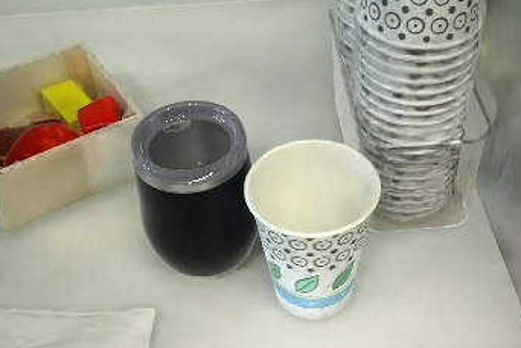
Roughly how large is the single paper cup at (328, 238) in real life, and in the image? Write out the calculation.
Physical span ~ 12.5 cm
Edge pixels: (296, 140), (348, 300)
Apparent span = sqrt((348 - 296)**2 + (300 - 140)**2) = 168 px
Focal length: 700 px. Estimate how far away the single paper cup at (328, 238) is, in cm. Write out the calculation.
Depth = focal length * physical span / apparent span = 700 * 12.5 / 168 = 52.1 cm
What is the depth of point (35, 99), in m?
0.655
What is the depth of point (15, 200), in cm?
55.2
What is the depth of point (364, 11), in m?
0.468
